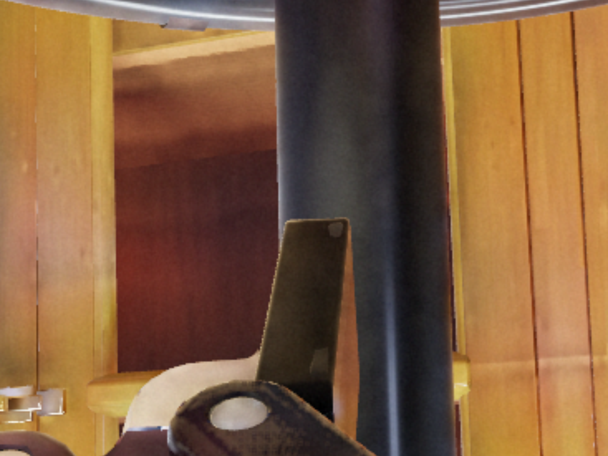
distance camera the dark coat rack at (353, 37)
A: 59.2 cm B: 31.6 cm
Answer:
B
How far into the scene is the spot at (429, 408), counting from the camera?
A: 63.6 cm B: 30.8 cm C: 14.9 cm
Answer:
B
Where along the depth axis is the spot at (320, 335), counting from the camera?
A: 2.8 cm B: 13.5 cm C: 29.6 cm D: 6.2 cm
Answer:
B
